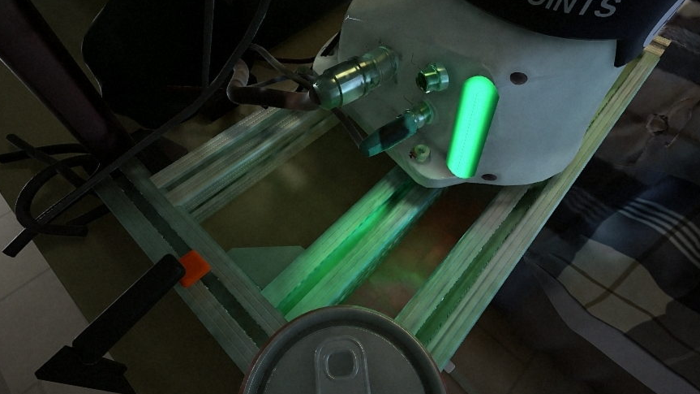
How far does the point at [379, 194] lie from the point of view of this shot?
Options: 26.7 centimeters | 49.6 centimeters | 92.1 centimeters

26.7 centimeters

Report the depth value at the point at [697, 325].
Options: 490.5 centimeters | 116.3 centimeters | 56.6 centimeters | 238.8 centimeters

56.6 centimeters

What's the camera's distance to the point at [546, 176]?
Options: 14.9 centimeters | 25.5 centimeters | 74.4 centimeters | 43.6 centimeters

25.5 centimeters

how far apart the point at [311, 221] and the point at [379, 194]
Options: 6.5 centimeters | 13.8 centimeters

6.5 centimeters

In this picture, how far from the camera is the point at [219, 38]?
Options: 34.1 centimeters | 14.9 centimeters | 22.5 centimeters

34.1 centimeters

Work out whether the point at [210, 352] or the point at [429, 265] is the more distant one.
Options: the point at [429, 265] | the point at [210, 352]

the point at [429, 265]

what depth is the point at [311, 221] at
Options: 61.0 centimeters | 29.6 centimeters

29.6 centimeters

